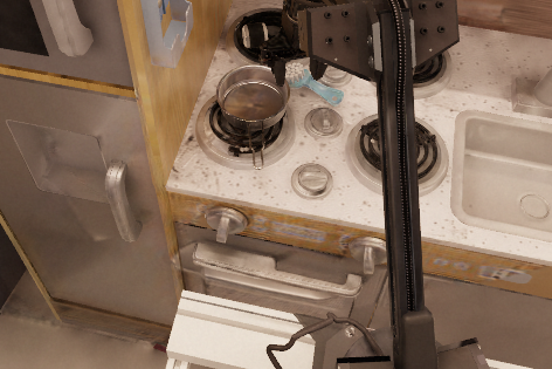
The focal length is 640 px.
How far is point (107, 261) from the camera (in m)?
1.033
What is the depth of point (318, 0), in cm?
62.4
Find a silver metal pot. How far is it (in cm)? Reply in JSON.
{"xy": [256, 90], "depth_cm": 87.3}
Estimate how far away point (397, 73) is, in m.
0.403
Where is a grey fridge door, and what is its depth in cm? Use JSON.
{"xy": [71, 185], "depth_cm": 89.7}
